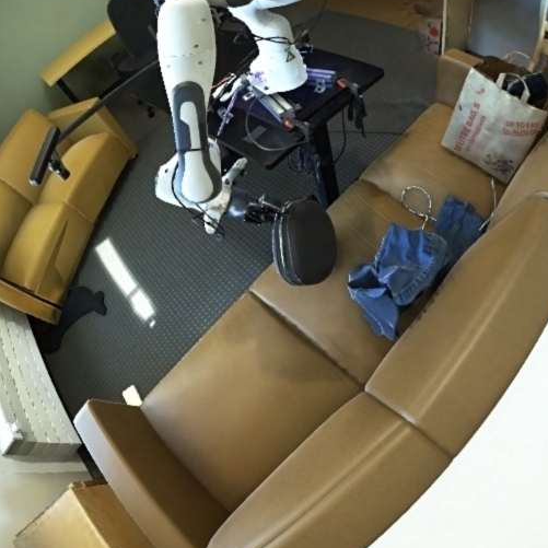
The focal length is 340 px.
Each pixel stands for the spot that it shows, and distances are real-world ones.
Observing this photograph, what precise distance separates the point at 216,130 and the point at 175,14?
0.650 meters

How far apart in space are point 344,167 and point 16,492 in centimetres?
224.5

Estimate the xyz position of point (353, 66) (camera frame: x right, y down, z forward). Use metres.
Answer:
(0.282, -0.770, 1.074)

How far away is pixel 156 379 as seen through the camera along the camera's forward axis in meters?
1.602

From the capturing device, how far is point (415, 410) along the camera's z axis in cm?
51.1

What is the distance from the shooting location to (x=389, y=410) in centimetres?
56.2

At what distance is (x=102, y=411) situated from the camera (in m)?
0.872

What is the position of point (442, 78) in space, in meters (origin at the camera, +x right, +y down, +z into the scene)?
(0.695, -0.836, 1.153)

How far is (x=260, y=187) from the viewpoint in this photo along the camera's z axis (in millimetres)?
1907

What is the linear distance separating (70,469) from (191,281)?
1.194m

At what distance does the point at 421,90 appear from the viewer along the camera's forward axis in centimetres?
193.1

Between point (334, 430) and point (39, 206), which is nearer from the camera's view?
point (334, 430)

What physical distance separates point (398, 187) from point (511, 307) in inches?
28.74

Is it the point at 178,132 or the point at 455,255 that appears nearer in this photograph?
the point at 178,132

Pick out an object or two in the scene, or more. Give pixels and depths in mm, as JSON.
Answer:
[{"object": "blue denim clothing", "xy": [419, 251], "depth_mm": 864}, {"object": "black oval case", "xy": [312, 256], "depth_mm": 911}, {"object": "white paper bag", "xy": [485, 140], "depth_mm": 937}]

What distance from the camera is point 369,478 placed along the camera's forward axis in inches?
18.72

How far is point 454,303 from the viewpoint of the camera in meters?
0.641

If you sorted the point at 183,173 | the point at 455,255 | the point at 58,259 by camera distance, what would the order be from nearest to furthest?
the point at 183,173 < the point at 455,255 < the point at 58,259
